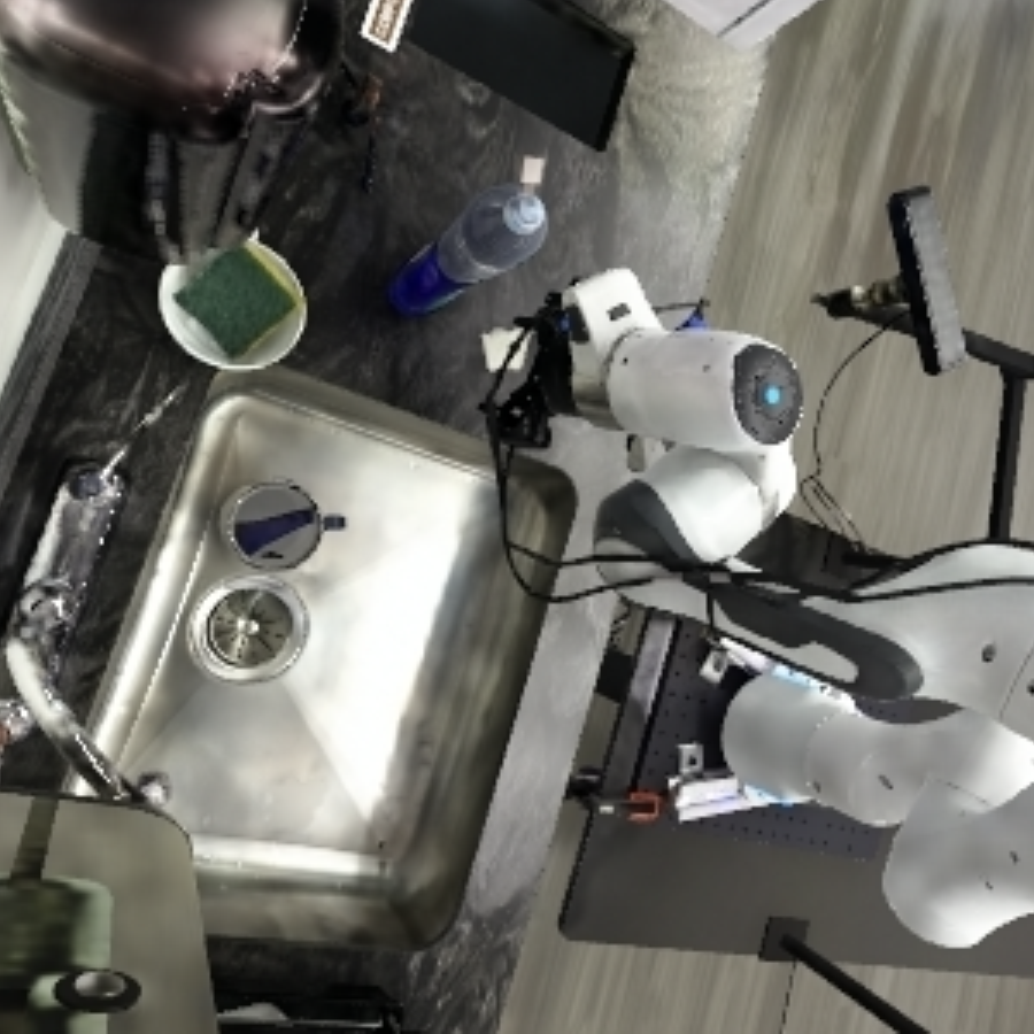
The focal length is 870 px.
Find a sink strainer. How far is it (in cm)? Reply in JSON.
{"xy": [267, 622], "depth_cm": 99.0}
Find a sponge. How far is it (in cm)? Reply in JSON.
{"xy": [246, 311], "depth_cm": 78.1}
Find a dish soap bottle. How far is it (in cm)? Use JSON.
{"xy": [508, 229], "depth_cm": 68.8}
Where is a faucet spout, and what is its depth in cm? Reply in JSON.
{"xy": [56, 718], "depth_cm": 49.7}
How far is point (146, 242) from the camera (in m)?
0.450
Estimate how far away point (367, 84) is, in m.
0.817
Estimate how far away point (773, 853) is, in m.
1.239
